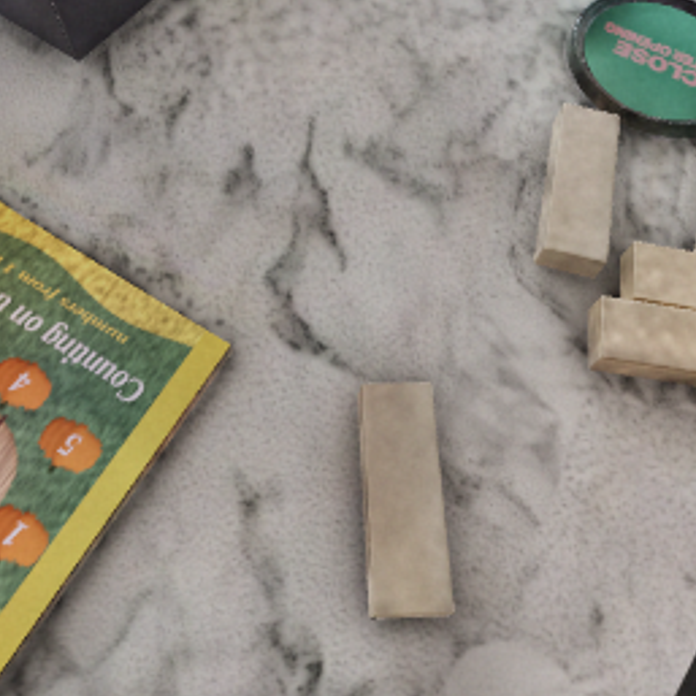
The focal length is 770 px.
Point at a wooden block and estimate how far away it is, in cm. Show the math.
Location: (402, 423)
Edge pixels: (397, 382), (412, 616)
Size in pixels = sqrt((412 - 397)**2 + (616 - 382)**2) = 234 px
Real size ~ 7.5 cm
Depth = focal length * real size / size in pixels = 770 * 7.5 / 234 = 24.7 cm
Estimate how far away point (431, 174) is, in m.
0.332
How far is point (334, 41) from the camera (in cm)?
36.3
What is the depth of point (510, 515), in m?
0.269
